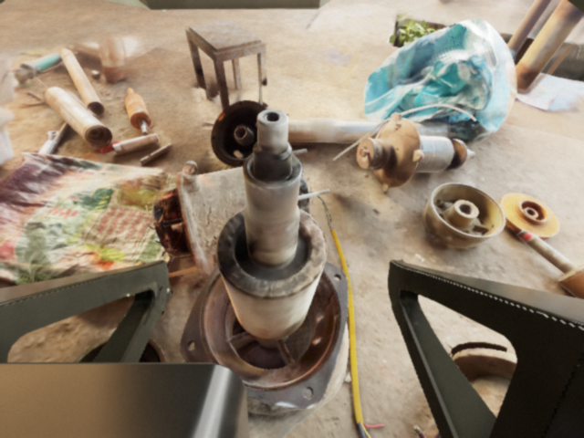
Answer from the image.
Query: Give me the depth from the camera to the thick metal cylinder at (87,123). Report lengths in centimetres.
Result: 102.6 cm
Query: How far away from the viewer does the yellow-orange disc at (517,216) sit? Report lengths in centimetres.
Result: 89.4 cm
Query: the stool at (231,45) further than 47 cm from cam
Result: yes
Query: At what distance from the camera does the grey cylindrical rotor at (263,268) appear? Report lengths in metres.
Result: 0.234 m
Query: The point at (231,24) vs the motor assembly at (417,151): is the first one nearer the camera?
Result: no
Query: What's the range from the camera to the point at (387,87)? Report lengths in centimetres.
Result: 122.5 cm
